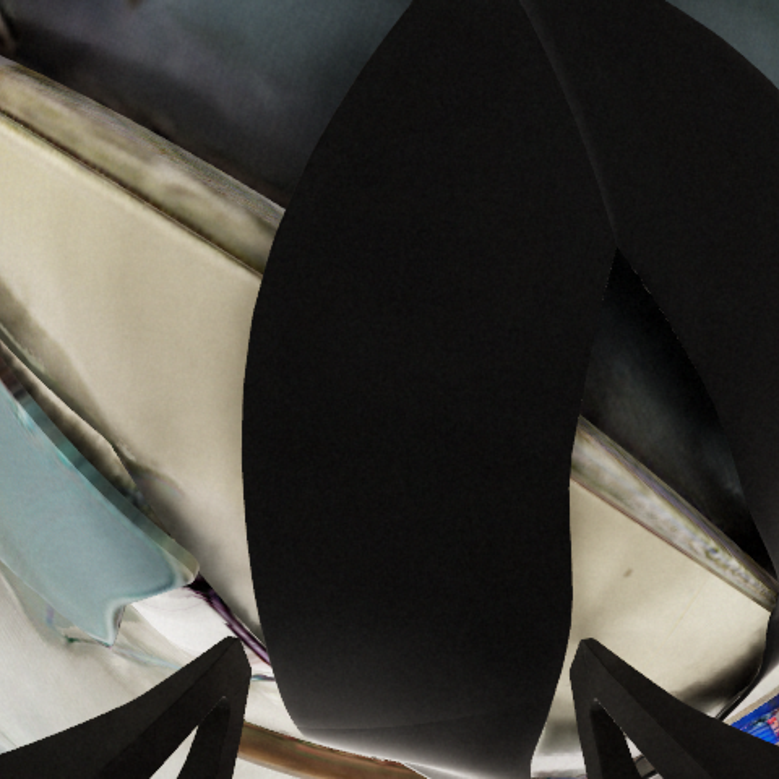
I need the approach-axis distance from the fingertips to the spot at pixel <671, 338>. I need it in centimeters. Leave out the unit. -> 1.5
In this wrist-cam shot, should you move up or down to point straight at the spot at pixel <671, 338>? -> up
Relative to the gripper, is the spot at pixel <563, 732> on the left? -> no
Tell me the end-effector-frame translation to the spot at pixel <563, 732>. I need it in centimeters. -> right by 6.0, down by 7.9 and forward by 1.8
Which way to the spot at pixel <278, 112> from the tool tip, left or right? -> left
